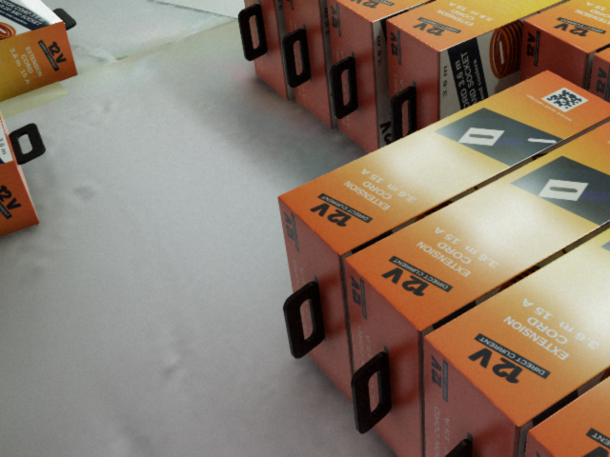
Prompt: Which object has the greater depth, the spot at pixel (512,161) or the spot at pixel (43,238)?
Response: Of the spot at pixel (512,161) and the spot at pixel (43,238), the camera is farther from the spot at pixel (43,238).

Prompt: Which object has the greater depth, the spot at pixel (493,407) or the spot at pixel (156,434)?
Response: Of the spot at pixel (493,407) and the spot at pixel (156,434), the camera is farther from the spot at pixel (156,434).

Prompt: Which object has the greater depth, the spot at pixel (549,225) or the spot at pixel (578,0)?
Response: Of the spot at pixel (549,225) and the spot at pixel (578,0), the camera is farther from the spot at pixel (578,0).

Prompt: Does the spot at pixel (587,145) sit beyond the 30 cm mark from the camera? True or false?
Response: true

Prompt: I'm wondering how far the spot at pixel (43,238) is from the spot at pixel (156,434). I need it in cm.
Response: The spot at pixel (156,434) and the spot at pixel (43,238) sit about 17.8 cm from each other.

Prompt: What's the as-the-crow-flies distance from the spot at pixel (512,161) to the spot at pixel (578,0)? I need it in cm.
Response: The distance of the spot at pixel (512,161) from the spot at pixel (578,0) is about 16.1 cm.

Prompt: From the spot at pixel (549,225), how far is the spot at pixel (587,145)? I need it in cm.
Response: The distance separating the spot at pixel (549,225) and the spot at pixel (587,145) is roughly 6.0 cm.

